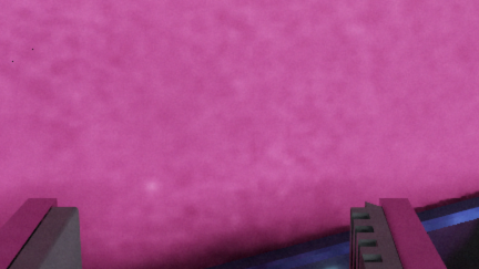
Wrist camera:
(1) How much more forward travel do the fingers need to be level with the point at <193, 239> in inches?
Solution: approximately 0.8 inches
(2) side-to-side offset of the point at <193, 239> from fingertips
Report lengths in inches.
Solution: left: 0.2 inches
